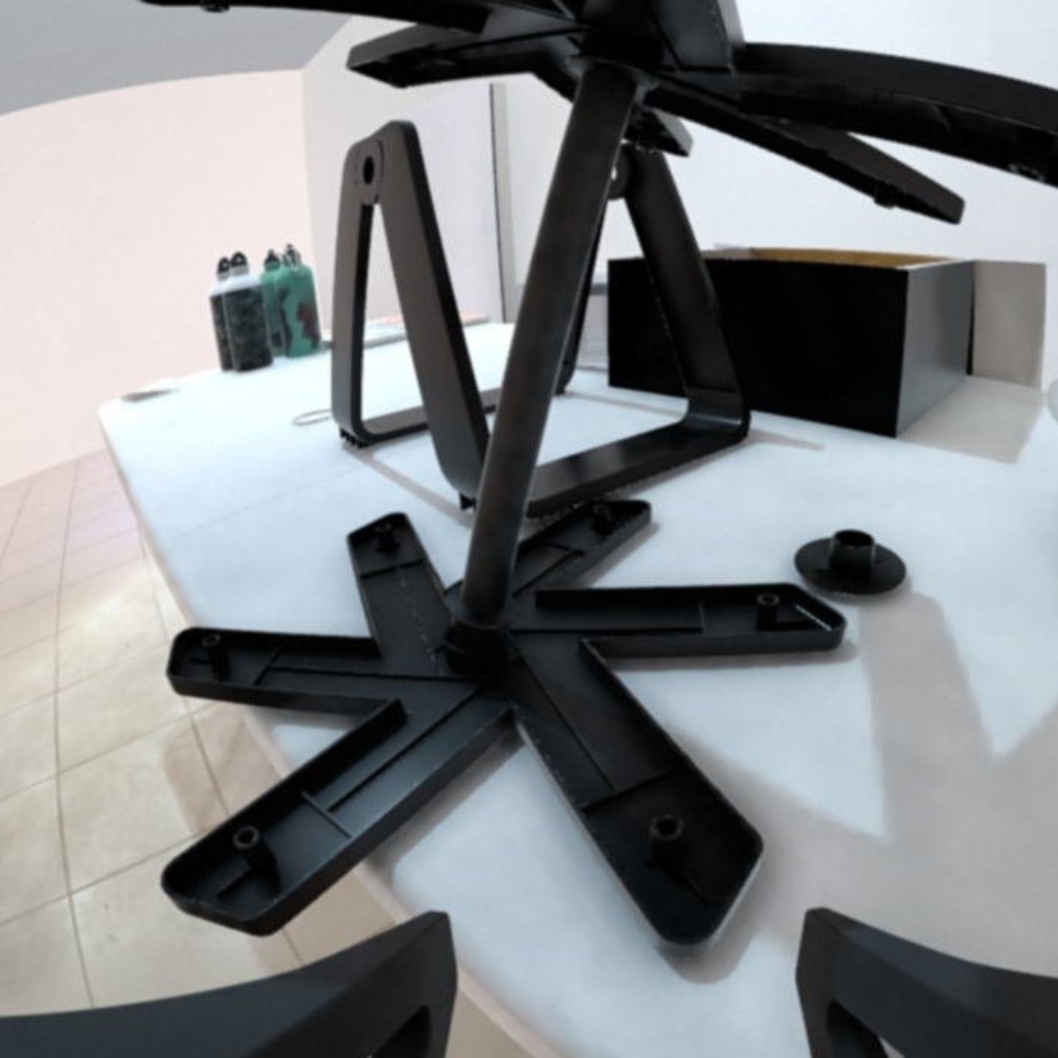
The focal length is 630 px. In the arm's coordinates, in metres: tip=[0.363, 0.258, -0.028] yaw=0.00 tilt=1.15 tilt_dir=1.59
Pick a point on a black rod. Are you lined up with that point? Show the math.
Black rod: at (602, 129)
Spot straight below the gripper: (635, 1050)
Offset right in the picture ≈ 0.000 m
Offset up in the picture ≈ 0.127 m
Picture right, in the arm's axes = (cos(yaw), sin(yaw)) = (cos(0.00), sin(0.00)) = (1.000, 0.000)
Picture up, in the arm's axes = (-sin(yaw), cos(yaw)) = (0.000, 1.000)
Move = offset right × picture right + offset up × picture up = 0.000 × (1.000, 0.000) + 0.127 × (0.000, 1.000) = (0.000, 0.127) m
New position = tip + move = (0.363, 0.258) + (0.000, 0.127) = (0.363, 0.385) m
Distance to move = √(0.000² + 0.127²) = 0.127 m
Lined up (within 0.02 m)? 0.127 ≥ 0.02, so no
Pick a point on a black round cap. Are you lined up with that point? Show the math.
Black round cap: at (869, 561)
Spot straight below the gripper: (635, 1050)
Offset right in the picture ≈ 0.104 m
Offset up in the picture ≈ 0.178 m
Picture right, in the arm's axes = (cos(yaw), sin(yaw)) = (cos(0.00), sin(0.00)) = (1.000, 0.000)
Picture up, in the arm's axes = (-sin(yaw), cos(yaw)) = (0.000, 1.000)
Move = offset right × picture right + offset up × picture up = 0.104 × (1.000, 0.000) + 0.178 × (0.000, 1.000) = (0.104, 0.178) m
New position = tip + move = (0.363, 0.258) + (0.104, 0.178) = (0.467, 0.436) m
Distance to move = √(0.104² + 0.178²) = 0.206 m
Lined up (within 0.02 m)? 0.206 ≥ 0.02, so no
